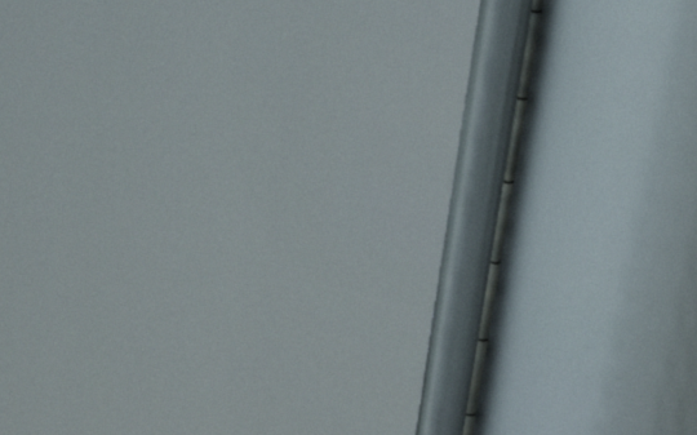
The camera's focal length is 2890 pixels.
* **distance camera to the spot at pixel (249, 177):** 71.4cm.
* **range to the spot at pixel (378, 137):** 69.4cm.
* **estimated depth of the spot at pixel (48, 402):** 77.6cm.
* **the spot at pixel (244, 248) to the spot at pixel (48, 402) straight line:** 8.5cm.
